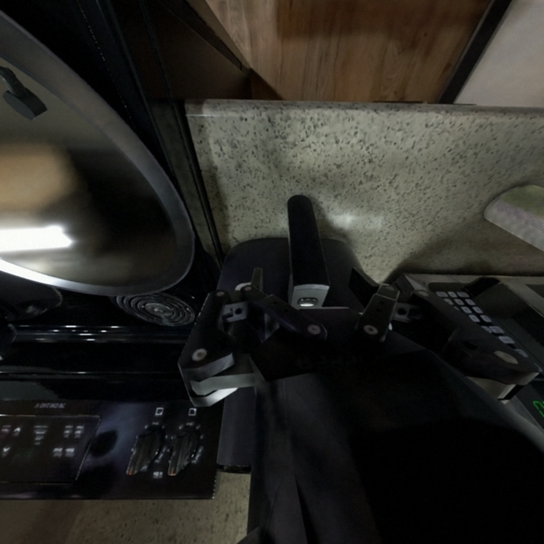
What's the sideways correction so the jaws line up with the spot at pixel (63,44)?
left: 17.7 cm

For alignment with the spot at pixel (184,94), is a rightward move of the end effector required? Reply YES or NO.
NO

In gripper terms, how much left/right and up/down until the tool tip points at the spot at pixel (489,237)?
right: 34.8 cm, then up: 0.7 cm

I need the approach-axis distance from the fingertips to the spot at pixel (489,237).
about 13.4 cm

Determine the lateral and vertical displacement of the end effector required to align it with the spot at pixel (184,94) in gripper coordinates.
left: 13.1 cm, then up: 17.4 cm

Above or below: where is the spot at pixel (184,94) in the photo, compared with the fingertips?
above

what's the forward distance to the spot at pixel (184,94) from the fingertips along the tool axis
about 8.5 cm

